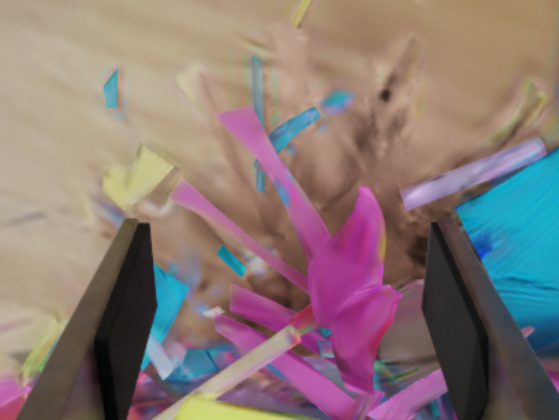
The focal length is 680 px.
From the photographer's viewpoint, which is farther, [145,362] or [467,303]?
[145,362]

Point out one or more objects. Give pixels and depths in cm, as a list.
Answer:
- light purple stick [412, 199]: 19.0 cm
- pink fringe [352, 257]: 19.0 cm
- yellow paper scrap [129, 188]: 19.5 cm
- long cream stick [264, 357]: 18.9 cm

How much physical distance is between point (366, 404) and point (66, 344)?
0.336 ft

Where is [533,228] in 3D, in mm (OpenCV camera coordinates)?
(72, 5, 194)

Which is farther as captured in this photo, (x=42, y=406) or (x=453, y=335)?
(x=453, y=335)

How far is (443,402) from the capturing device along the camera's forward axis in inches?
8.85

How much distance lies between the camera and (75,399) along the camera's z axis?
0.425ft

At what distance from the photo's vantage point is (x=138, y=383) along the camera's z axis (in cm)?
22.4

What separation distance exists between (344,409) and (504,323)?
2.88 inches

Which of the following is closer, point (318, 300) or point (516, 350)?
point (516, 350)

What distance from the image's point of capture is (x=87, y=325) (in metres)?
0.14

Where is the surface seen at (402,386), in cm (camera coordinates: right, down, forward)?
(3.9, 5.6, 22.0)

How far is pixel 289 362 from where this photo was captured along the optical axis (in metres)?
0.20

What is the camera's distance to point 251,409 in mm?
197

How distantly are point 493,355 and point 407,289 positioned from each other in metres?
0.07

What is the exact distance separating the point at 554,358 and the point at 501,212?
50 millimetres

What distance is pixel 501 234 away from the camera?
19.5cm

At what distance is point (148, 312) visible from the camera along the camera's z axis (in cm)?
18.6
